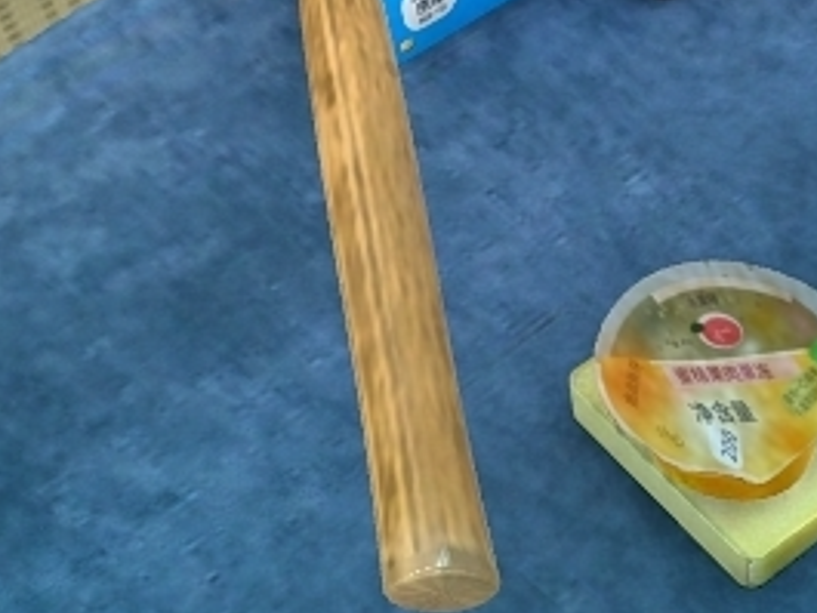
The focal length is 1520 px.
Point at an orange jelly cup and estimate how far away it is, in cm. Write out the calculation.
Location: (704, 352)
Edges: (658, 464), (786, 276)
Size in pixels = √((786 − 658)² + (464 − 276)²) = 227 px
Physical size ≈ 9.0 cm
Distance from the camera = focal length × physical size / size in pixels = 1520 × 9.0 / 227 = 60.3 cm
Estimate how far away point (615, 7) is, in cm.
77.8
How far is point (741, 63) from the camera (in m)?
0.748
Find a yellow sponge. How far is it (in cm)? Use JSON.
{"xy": [787, 528], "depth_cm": 57.2}
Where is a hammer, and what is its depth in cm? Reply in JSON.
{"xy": [436, 466], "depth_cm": 32.5}
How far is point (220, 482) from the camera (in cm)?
63.8
